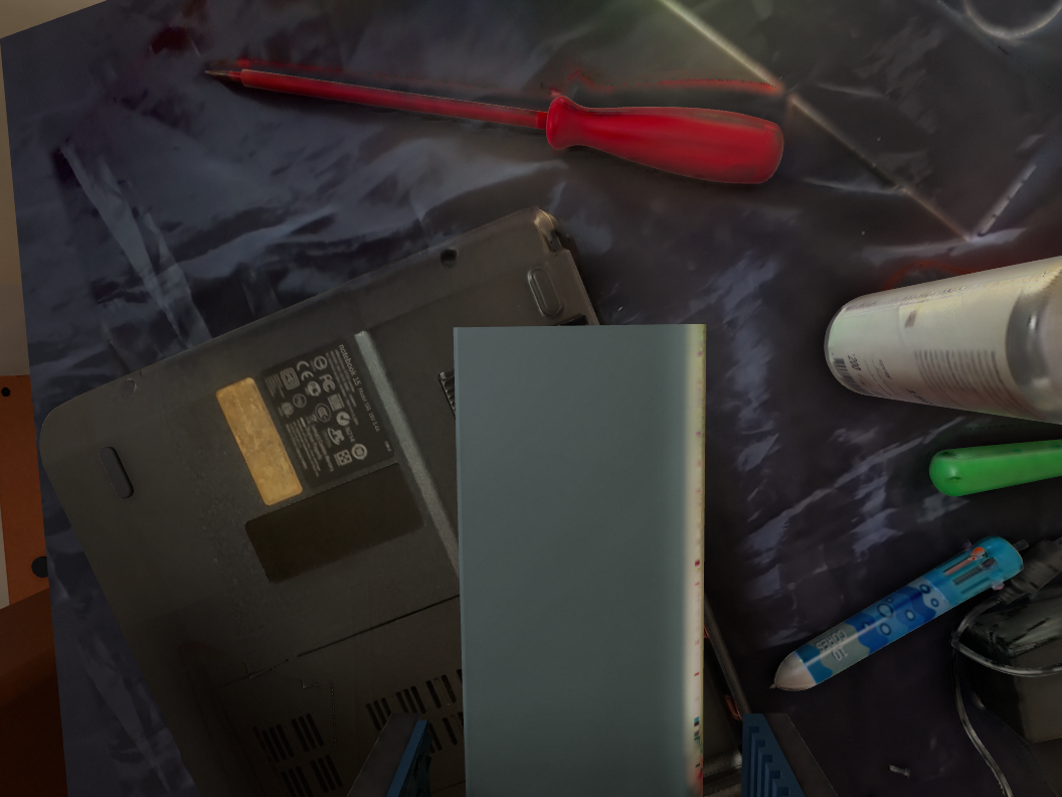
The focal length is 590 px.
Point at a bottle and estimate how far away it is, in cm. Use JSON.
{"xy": [1060, 303], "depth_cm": 14.9}
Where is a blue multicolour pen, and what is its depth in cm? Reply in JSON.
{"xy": [942, 581], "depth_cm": 27.6}
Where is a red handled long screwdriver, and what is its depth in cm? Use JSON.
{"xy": [714, 143], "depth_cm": 24.8}
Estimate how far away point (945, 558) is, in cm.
29.0
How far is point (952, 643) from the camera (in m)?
0.281
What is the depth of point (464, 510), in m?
0.105
